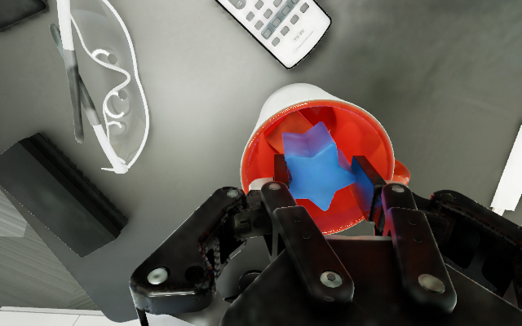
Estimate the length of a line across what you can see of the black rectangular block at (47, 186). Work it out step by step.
Real size ~ 12.4 cm
Endpoints: (9, 147), (104, 245)
Size in the image = sqrt((104 - 9)**2 + (245 - 147)**2) = 136 px
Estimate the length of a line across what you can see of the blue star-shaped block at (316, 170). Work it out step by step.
Real size ~ 4.9 cm
Endpoints: (297, 132), (331, 200)
Size in the image = sqrt((331 - 297)**2 + (200 - 132)**2) = 76 px
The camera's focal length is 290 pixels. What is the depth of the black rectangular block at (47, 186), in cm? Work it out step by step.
Distance = focal length * real size / size in the image = 290 * 12.4 / 136 = 26.4 cm
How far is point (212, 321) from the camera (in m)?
0.079
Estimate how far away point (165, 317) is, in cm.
8.1
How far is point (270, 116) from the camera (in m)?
0.156
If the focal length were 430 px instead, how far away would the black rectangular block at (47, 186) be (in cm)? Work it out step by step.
Distance = focal length * real size / size in the image = 430 * 12.4 / 136 = 39.2 cm
